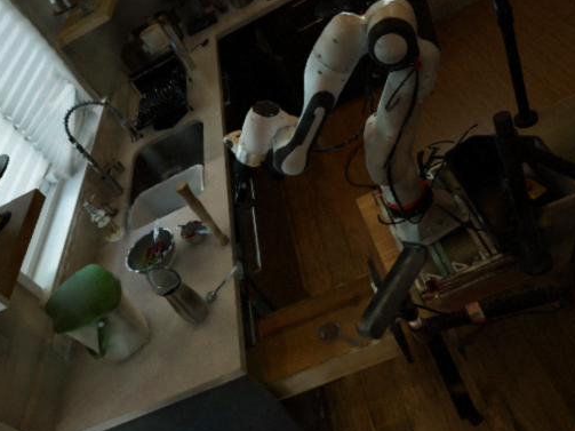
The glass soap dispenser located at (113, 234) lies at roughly 2.06 meters from the camera.
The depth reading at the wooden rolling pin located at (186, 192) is 1.59 meters.
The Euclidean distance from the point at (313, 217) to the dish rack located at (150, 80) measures 1.21 meters.
